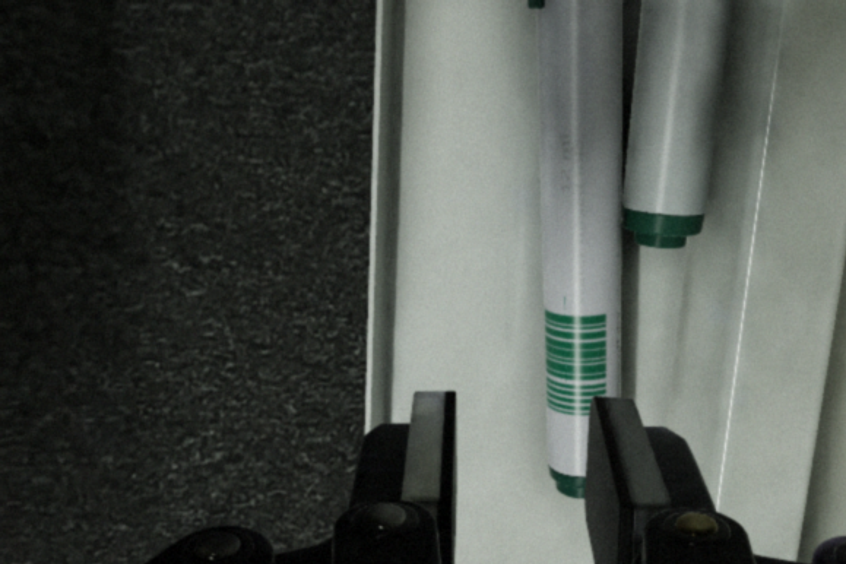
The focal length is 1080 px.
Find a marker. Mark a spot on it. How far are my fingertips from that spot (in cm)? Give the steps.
Where the fingertips would meet: at (520, 450), depth ≈ 17.1 cm
Marker: at (579, 31), depth ≈ 21.1 cm
Ahead = object depth - fingertip depth = 21.1 - 17.1 = 4.0 cm
Right of the fingertips ≈ 1.3 cm
Down from the fingertips ≈ -7.8 cm
Straight-line distance = sqrt(ahead^2 + right^2 + down^2) = sqrt(4.0^2 + 1.3^2 + (-7.8)^2) = 8.9 cm
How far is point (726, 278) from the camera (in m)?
0.23
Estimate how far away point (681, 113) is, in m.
0.22
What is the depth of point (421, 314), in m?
0.24
